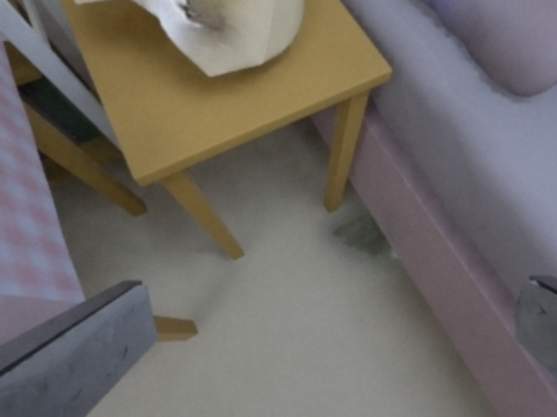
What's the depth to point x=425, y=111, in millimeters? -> Around 526 mm.
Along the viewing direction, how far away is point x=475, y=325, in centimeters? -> That's 58.4 cm.
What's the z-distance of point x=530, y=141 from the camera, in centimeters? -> It's about 43.3 cm away.
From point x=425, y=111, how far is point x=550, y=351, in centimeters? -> Looks like 55.6 cm.
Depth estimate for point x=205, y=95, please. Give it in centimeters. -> Somewhere near 51.4 cm.
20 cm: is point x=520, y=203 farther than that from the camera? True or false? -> true
